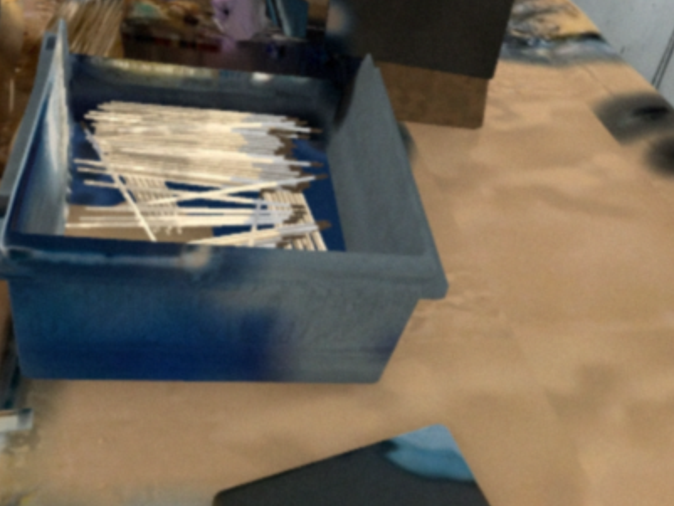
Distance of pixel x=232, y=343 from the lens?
around 0.624 metres

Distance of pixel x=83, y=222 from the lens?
around 0.774 metres

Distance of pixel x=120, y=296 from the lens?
around 0.581 metres

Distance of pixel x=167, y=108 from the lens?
around 0.899 metres

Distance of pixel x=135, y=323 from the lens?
around 0.600 metres

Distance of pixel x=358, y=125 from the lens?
around 0.830 metres

